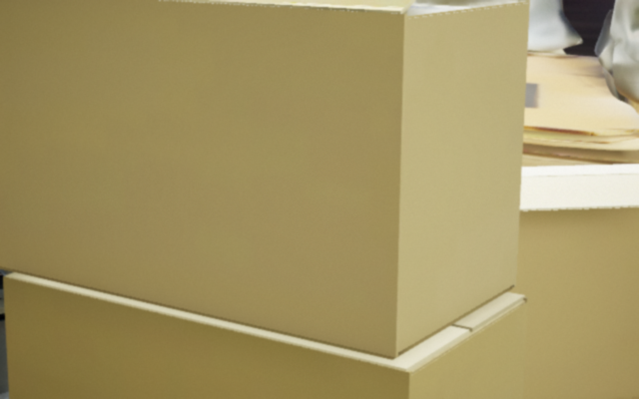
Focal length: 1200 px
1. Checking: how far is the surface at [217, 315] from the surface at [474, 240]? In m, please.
0.247
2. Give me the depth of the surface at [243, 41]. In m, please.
1.032
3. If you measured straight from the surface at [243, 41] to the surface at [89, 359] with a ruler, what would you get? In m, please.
0.373
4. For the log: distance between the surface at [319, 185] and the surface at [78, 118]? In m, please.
0.279
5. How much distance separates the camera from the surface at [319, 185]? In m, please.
1.016
